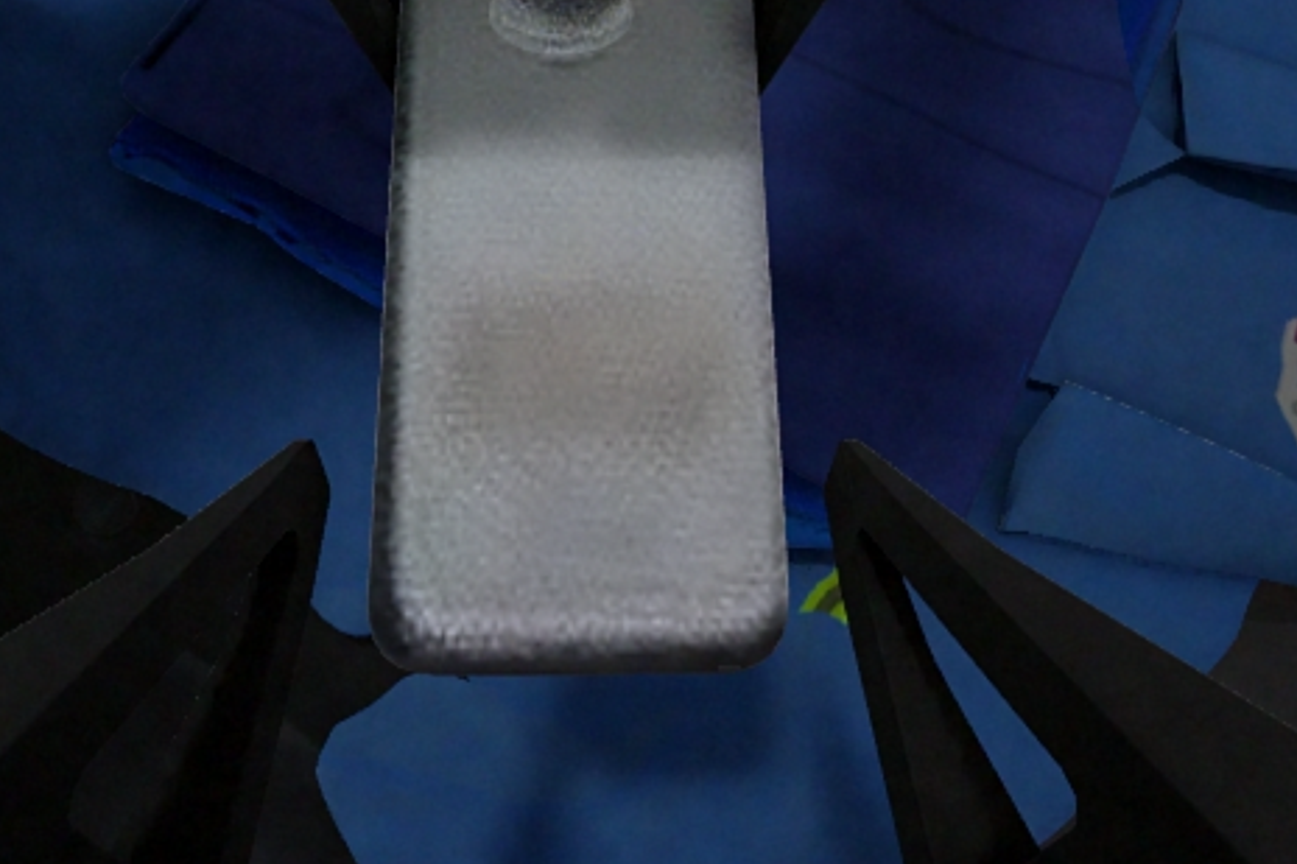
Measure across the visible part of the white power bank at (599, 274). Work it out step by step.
Physical size ~ 6.8 cm
Edges: (385, 274), (768, 274)
Apparent size = 768 - 385 = 383 px
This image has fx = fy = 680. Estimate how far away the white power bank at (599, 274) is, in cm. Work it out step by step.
Depth = focal length * physical size / apparent size = 680 * 6.8 / 383 = 12.1 cm
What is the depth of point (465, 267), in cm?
12.2
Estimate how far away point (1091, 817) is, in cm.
6.2
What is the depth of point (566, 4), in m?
0.13
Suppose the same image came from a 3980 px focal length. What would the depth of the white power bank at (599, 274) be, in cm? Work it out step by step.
Depth = focal length * physical size / apparent size = 3980 * 6.8 / 383 = 70.7 cm
